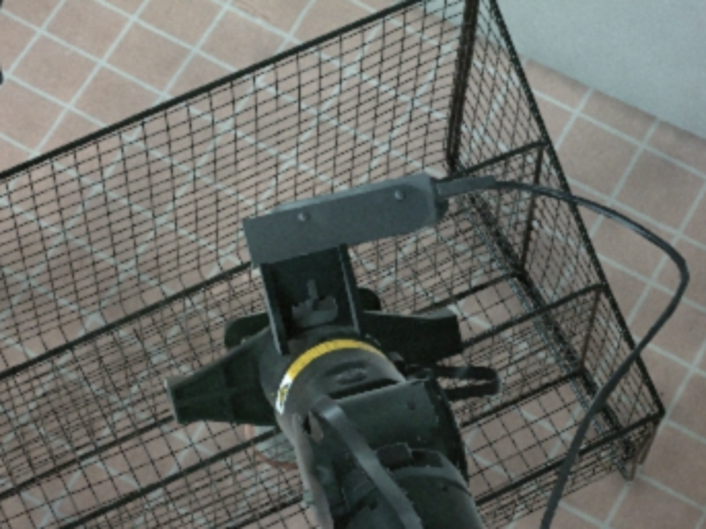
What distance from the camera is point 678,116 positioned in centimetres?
137.3

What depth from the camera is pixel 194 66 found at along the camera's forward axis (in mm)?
1395

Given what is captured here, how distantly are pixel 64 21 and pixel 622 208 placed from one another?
383 mm

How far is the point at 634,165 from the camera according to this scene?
4.489ft

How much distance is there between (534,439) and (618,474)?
5.4 centimetres

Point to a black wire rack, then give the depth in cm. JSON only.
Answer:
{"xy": [460, 83], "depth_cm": 124.2}

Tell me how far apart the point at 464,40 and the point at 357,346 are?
0.302 metres

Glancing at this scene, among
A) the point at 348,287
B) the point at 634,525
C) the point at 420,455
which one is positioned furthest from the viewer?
the point at 634,525

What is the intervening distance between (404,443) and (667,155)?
1.859 feet

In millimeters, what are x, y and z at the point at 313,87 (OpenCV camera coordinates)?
(-25, -115, 1390)

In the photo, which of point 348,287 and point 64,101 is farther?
point 64,101

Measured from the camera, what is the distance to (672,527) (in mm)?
1265

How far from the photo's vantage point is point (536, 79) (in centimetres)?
139.4

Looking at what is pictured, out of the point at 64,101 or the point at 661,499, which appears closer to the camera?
the point at 661,499

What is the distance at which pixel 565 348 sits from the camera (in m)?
1.214

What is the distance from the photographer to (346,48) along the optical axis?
1.403 meters

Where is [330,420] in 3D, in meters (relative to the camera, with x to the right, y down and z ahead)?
(-0.009, 0.060, 0.817)

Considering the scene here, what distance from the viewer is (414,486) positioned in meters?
0.845
